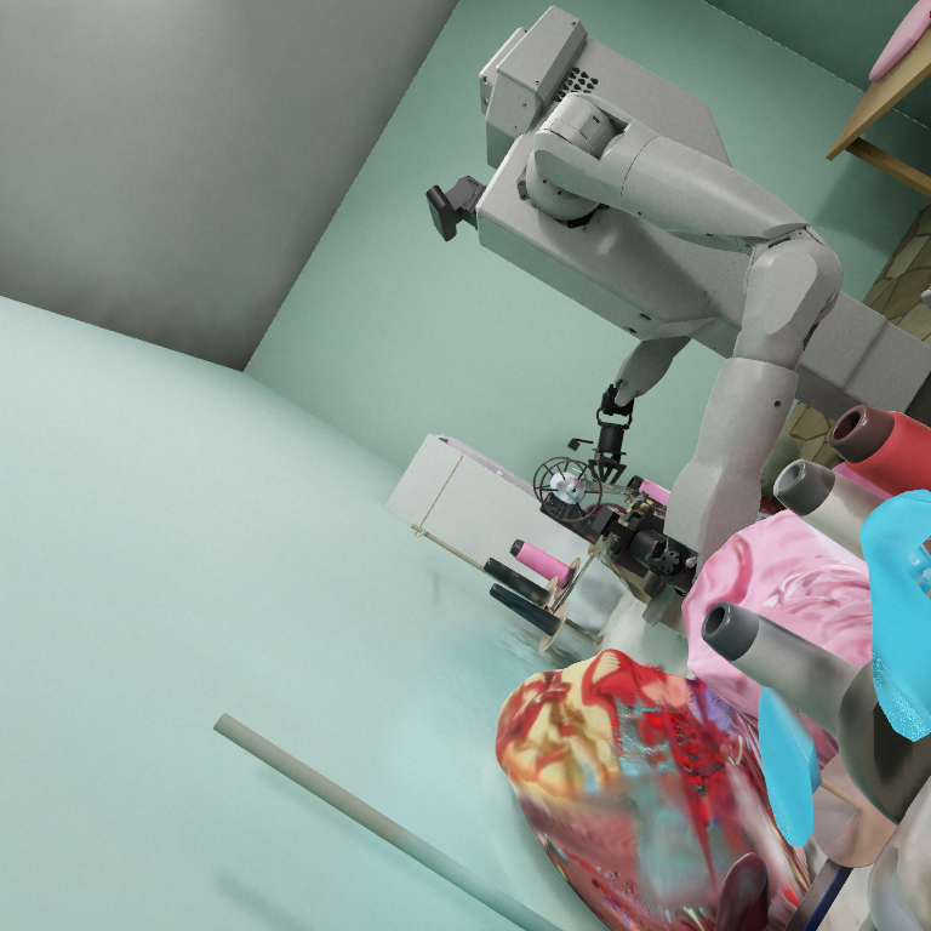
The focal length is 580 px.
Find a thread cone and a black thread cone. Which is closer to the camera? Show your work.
Thread cone: pixel (839, 509), depth: about 43.3 cm
Black thread cone: pixel (525, 587), depth: about 141.0 cm
Comparison: 43.3 < 141.0
Closer to the camera: thread cone
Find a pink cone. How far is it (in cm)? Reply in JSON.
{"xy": [540, 566], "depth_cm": 149.0}
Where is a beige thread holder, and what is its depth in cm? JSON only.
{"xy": [564, 612], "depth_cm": 132.2}
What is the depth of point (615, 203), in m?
0.93
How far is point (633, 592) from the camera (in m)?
1.14
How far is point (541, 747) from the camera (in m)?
0.66
